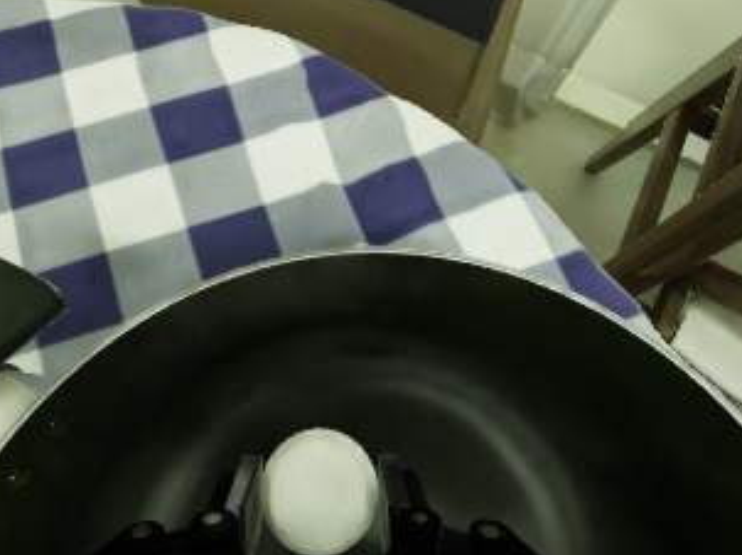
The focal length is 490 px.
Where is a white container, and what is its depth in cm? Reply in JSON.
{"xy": [305, 480], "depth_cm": 14.4}
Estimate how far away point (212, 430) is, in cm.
22.6
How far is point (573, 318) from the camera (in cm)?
15.0
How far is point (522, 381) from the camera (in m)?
0.216
